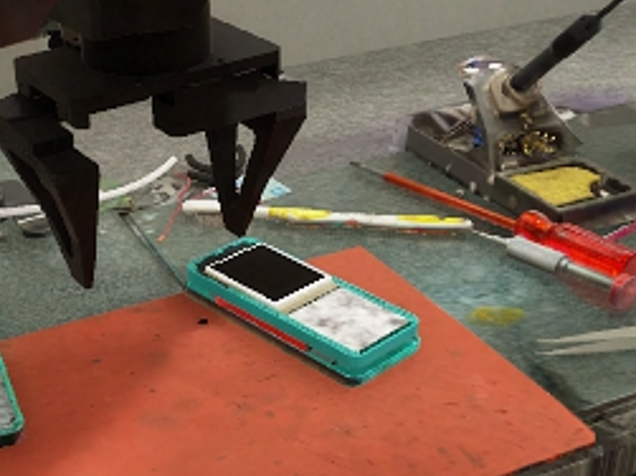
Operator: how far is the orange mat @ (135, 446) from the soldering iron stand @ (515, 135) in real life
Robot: 33.7 cm
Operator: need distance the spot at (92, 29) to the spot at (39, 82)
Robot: 4.1 cm
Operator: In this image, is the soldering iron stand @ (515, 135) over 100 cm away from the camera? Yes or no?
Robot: no
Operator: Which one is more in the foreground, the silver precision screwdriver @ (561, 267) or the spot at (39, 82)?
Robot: the spot at (39, 82)
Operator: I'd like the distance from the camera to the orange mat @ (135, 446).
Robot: 50.9 cm
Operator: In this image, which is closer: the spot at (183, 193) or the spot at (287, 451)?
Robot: the spot at (287, 451)
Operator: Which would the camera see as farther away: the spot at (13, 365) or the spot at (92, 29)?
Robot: the spot at (13, 365)
